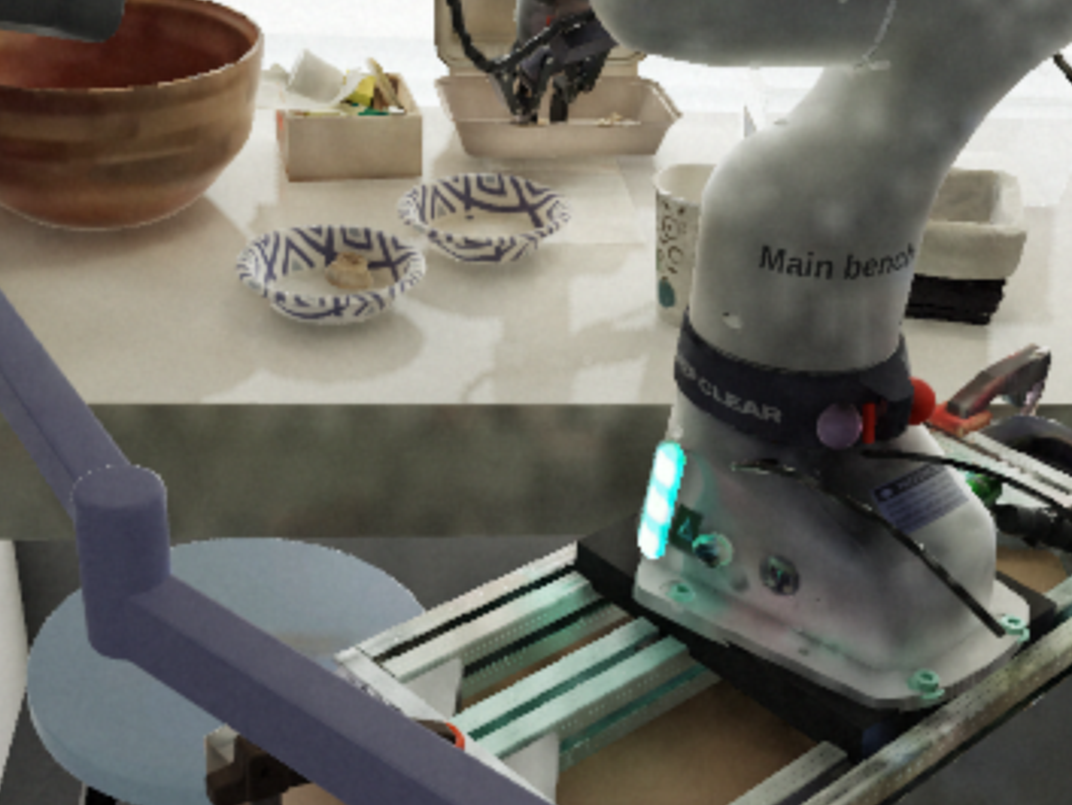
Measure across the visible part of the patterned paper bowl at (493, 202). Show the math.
Physical span ≈ 14.6 cm
Edge pixels: (398, 218), (570, 218)
Span in pixels = 570 − 398 = 172 px
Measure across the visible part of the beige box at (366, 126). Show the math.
Physical span ≈ 13.8 cm
Edge pixels: (276, 130), (421, 125)
Span in pixels = √((421 − 276)² + (130 − 125)²) = 145 px
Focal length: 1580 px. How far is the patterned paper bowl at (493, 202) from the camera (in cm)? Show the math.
Distance = focal length × physical span / span in pixels = 1580 × 14.6 / 172 = 134.1 cm
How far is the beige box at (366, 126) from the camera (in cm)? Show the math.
Distance = focal length × physical span / span in pixels = 1580 × 13.8 / 145 = 150.4 cm
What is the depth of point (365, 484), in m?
1.173
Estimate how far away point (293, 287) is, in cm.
129.0
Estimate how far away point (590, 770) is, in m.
0.808
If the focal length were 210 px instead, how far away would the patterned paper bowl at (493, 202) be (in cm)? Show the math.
Distance = focal length × physical span / span in pixels = 210 × 14.6 / 172 = 17.8 cm
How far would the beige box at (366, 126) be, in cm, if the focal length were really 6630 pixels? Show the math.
Distance = focal length × physical span / span in pixels = 6630 × 13.8 / 145 = 631.0 cm
